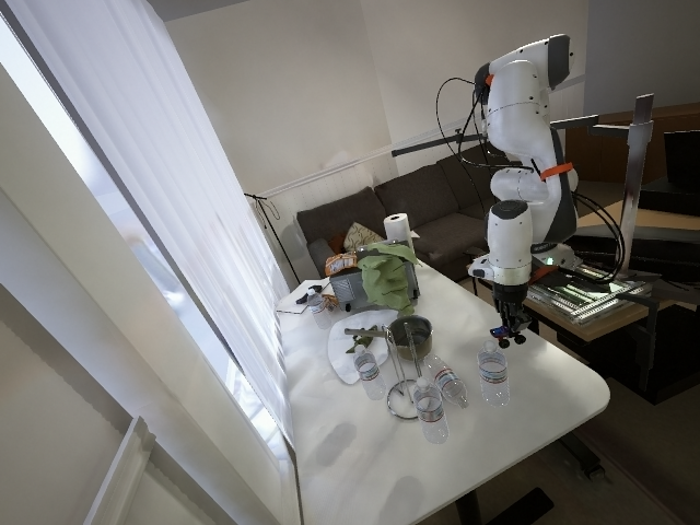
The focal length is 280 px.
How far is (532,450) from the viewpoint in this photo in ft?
2.004

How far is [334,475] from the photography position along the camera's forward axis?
0.687m

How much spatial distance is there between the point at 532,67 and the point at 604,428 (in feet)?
4.911

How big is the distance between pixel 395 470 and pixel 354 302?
2.159ft

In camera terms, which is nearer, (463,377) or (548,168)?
(548,168)

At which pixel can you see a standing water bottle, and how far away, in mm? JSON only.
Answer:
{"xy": [496, 374], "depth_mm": 650}

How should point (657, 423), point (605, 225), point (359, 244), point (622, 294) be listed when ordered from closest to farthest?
point (622, 294), point (605, 225), point (657, 423), point (359, 244)

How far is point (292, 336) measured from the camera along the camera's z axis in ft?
4.076

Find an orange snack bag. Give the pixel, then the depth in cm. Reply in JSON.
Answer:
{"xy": [340, 261], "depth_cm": 121.6}

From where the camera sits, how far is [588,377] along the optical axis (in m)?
0.707

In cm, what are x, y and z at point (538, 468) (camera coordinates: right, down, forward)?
(79.5, 86.9, 117.3)

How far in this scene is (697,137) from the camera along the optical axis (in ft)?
3.463

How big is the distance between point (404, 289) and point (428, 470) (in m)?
0.607

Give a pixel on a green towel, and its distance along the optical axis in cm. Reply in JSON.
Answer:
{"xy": [387, 284], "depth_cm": 108.2}

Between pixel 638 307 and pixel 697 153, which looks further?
pixel 697 153

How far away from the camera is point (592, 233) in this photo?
0.995 meters

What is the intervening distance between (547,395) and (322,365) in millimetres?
685

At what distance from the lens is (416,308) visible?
1.150m

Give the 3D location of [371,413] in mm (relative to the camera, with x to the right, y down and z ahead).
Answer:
(61, 436, 801)

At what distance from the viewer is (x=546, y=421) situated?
25.61 inches
